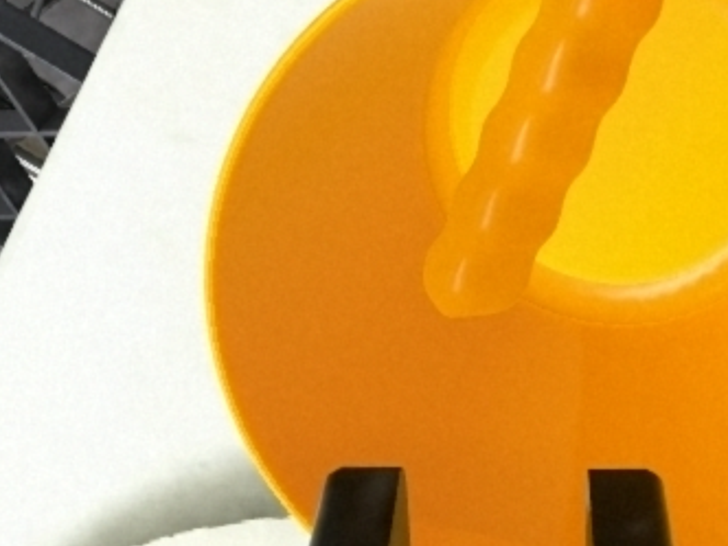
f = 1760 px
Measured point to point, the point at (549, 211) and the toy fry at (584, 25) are 0.028 metres apart.
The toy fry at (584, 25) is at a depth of 0.194 metres.
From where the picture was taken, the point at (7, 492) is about 0.280 metres away.
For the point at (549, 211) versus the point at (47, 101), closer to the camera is the point at (549, 211).
